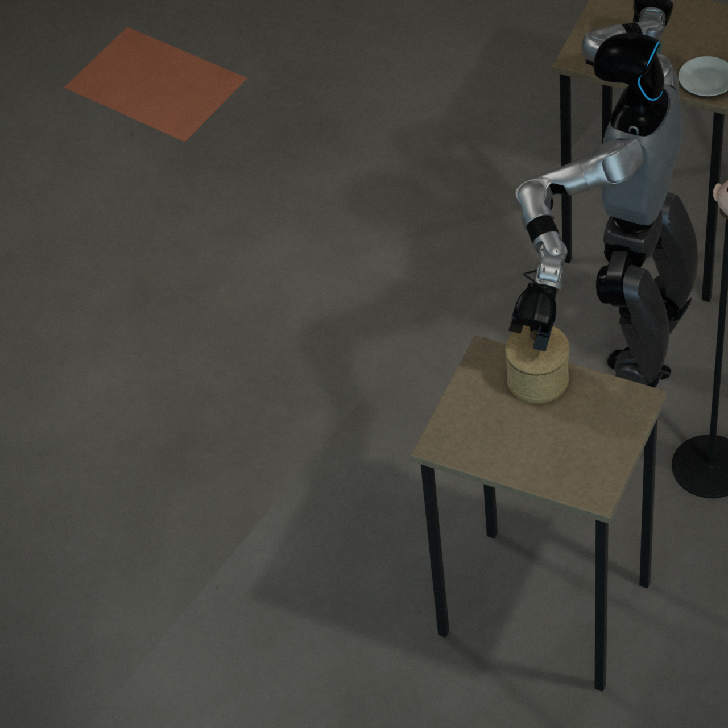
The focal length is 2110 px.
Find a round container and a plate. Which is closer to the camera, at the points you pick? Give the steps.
Round container: at (557, 386), depth ≈ 441.9 cm
Plate: at (695, 77), depth ≈ 501.6 cm
Compare the depths: 441.9 < 501.6
Closer: round container
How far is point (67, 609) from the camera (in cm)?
507.3
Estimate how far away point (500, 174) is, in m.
5.870
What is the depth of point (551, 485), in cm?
430.5
